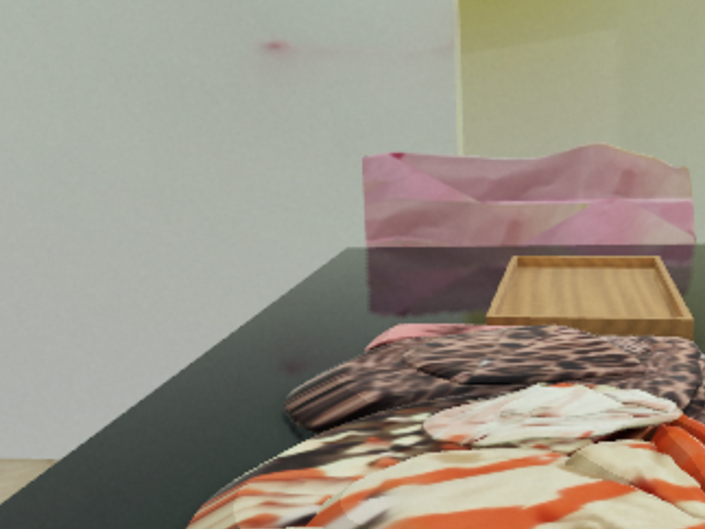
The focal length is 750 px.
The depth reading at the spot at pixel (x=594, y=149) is one thousand three hundred ninety-eight millimetres.
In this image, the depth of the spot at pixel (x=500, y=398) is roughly five hundred fifty-six millimetres.
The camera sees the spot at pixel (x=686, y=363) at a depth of six hundred thirteen millimetres.
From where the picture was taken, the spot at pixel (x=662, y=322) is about seven hundred sixty-four millimetres away.
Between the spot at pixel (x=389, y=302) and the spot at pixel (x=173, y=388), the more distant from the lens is the spot at pixel (x=389, y=302).
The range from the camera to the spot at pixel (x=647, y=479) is four hundred twenty-five millimetres.
